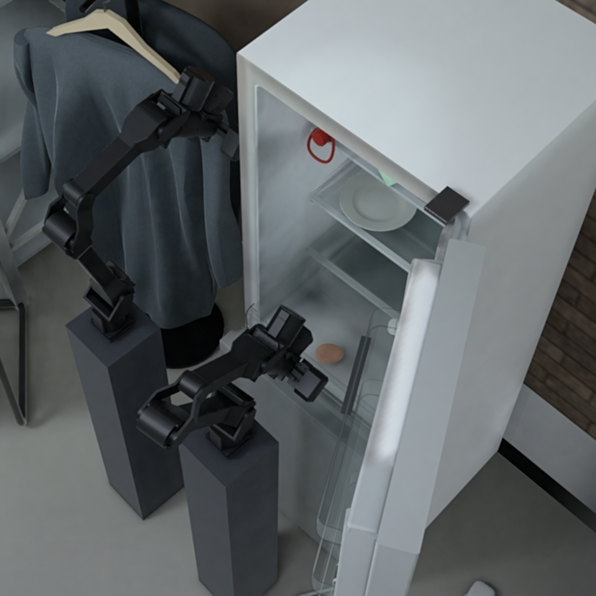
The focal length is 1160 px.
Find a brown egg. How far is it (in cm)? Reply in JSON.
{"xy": [331, 354], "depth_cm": 243.4}
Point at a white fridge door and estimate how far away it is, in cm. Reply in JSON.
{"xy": [428, 353], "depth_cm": 157.7}
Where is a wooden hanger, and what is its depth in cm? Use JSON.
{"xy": [117, 22], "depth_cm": 224.5}
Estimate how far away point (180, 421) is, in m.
1.909
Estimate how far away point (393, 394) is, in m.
1.575
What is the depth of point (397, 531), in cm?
143.5
